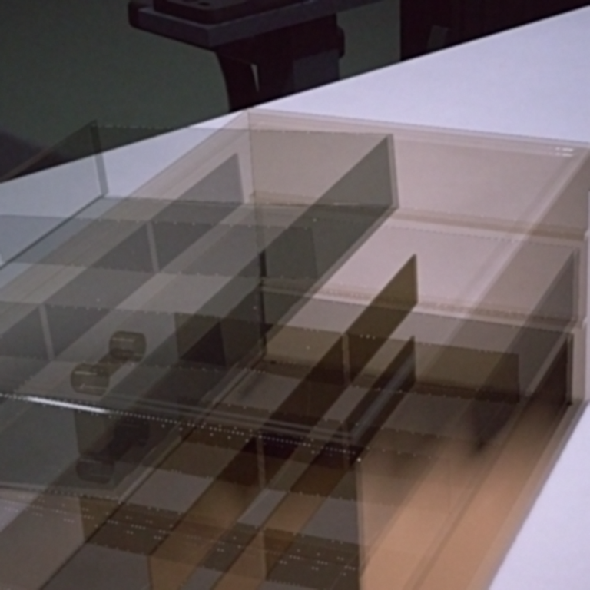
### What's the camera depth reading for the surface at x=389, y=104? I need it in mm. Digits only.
960

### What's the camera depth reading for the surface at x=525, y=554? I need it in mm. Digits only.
529

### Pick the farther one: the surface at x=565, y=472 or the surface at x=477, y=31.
surface at x=477, y=31

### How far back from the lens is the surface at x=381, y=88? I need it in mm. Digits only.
989

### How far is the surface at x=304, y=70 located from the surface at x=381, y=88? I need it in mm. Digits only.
190

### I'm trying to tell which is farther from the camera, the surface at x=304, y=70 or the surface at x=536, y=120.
surface at x=304, y=70

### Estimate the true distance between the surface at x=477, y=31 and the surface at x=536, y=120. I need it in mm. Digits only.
1369

